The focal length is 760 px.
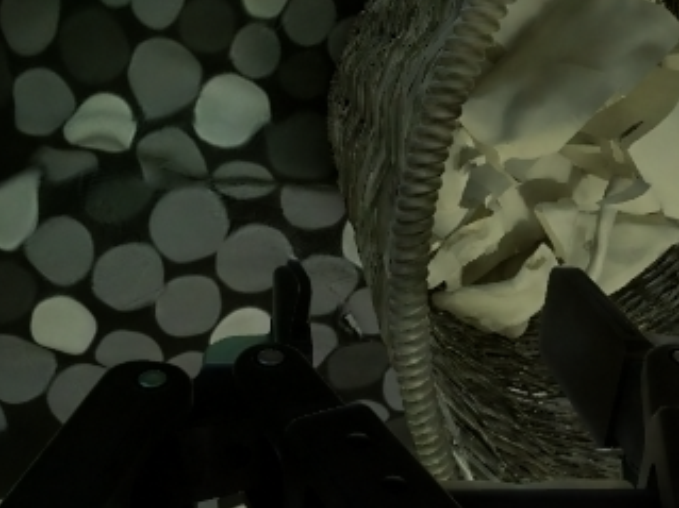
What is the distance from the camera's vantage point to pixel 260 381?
0.113 m

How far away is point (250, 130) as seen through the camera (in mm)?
423

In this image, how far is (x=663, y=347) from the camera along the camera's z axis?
0.129 meters

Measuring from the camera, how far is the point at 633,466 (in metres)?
0.134

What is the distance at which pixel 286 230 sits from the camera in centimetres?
43.8

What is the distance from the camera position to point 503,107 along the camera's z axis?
0.324 meters

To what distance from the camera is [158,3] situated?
15.90 inches

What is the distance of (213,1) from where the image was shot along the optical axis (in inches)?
15.90

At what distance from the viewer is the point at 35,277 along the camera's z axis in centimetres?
44.7
